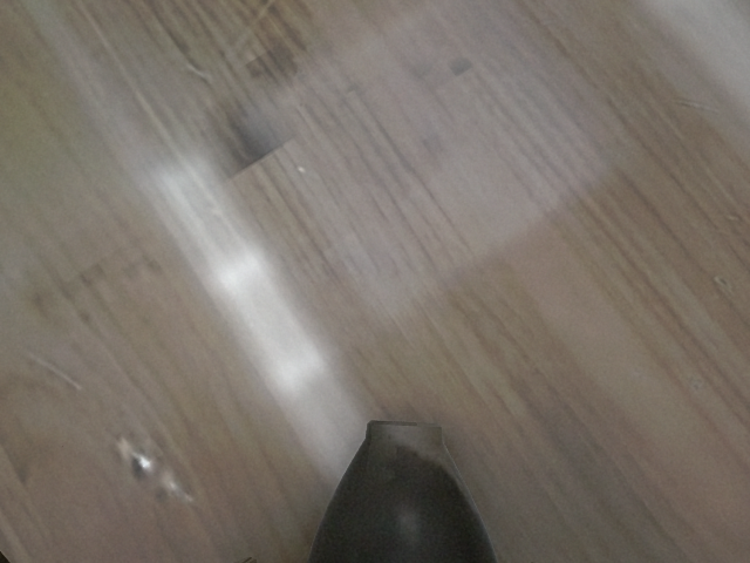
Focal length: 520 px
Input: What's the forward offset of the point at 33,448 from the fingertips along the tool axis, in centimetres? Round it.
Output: 2
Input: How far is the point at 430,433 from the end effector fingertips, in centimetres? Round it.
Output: 4
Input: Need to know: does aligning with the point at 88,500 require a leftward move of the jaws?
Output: Yep
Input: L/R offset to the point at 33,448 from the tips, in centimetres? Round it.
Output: 11 to the left
